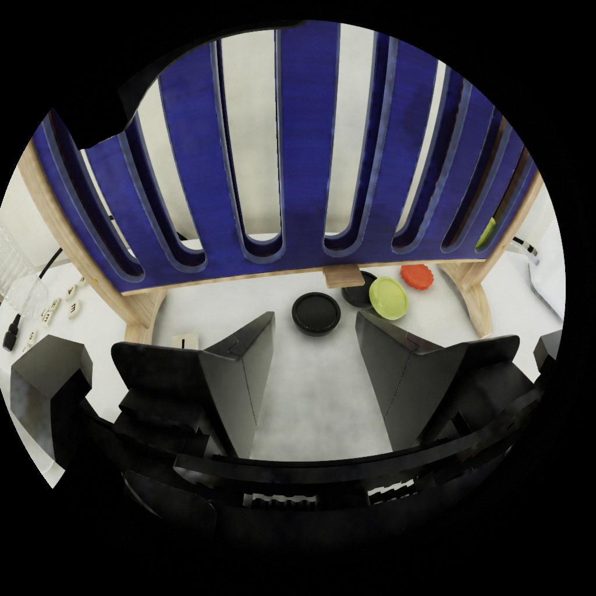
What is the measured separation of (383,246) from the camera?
9.6 cm

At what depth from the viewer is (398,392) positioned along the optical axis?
0.218ft

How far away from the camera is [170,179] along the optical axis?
19.8 cm

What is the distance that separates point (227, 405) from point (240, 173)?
0.230m

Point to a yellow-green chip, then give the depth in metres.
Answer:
(394, 297), 0.143 metres

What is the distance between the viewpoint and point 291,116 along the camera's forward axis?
0.047 meters

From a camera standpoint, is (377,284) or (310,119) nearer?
(310,119)

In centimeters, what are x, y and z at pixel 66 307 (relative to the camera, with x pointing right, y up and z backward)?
(-27.4, -1.1, -14.6)

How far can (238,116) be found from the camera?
5.92 inches

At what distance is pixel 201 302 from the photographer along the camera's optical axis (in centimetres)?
15.2

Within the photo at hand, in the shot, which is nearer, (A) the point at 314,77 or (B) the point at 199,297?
(A) the point at 314,77

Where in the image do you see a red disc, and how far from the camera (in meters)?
(414, 278), 0.161 meters

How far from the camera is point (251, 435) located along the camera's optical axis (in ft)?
0.223

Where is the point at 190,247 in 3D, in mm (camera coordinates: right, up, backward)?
(-109, 52, -194)

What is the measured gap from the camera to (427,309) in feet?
0.487

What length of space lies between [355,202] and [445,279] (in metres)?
0.140

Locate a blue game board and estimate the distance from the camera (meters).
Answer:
(468, 145), 0.052 meters

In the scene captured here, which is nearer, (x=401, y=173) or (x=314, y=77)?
(x=314, y=77)

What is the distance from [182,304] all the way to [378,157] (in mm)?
159

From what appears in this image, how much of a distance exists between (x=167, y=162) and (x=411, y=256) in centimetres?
26.0
